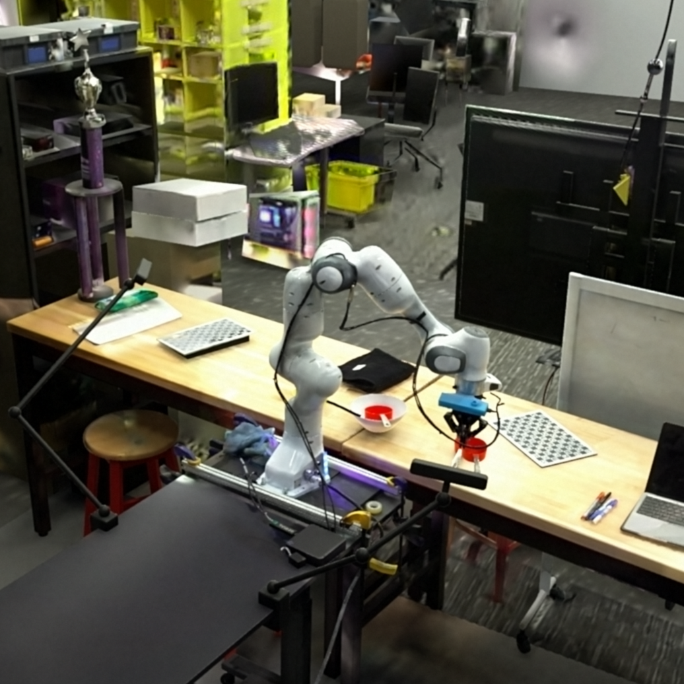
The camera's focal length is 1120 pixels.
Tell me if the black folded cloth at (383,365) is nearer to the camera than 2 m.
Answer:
nope
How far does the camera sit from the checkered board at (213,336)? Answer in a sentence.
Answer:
Seen from the camera, the checkered board at (213,336) lies at a depth of 3.99 m.
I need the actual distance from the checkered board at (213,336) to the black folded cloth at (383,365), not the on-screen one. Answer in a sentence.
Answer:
Going straight from the checkered board at (213,336) to the black folded cloth at (383,365) covers 0.65 m.
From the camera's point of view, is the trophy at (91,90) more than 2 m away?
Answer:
yep
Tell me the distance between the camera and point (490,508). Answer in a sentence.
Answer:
From the look of it, point (490,508) is 3.11 m from the camera.
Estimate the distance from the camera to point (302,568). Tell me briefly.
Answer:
Point (302,568) appears at a camera distance of 2.88 m.
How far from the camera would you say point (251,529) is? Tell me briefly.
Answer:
The camera depth at point (251,529) is 3.04 m.
